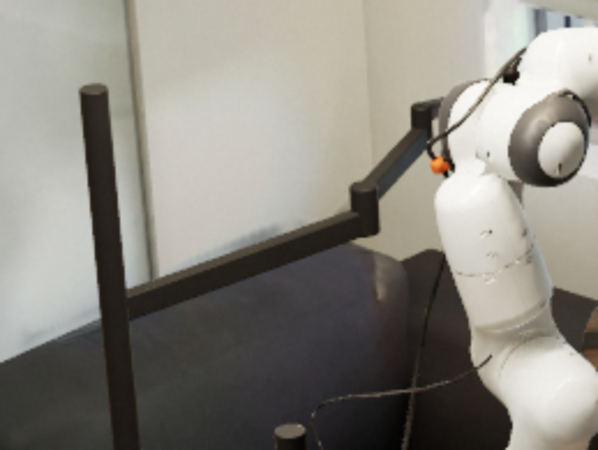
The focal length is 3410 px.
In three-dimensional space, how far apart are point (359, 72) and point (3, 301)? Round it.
Roughly 3 feet.

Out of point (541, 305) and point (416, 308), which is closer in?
Point (541, 305) sits closer.

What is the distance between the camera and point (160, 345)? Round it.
Point (160, 345) sits about 19 feet away.

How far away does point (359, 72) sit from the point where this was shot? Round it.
The camera is 21 feet from point (359, 72).

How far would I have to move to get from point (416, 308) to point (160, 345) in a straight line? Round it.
That's roughly 2 feet.

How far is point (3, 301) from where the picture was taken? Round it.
It's about 19 feet away.

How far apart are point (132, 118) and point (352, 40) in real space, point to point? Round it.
It comes to 2 feet.

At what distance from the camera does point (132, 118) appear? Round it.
Estimated at 19 feet.

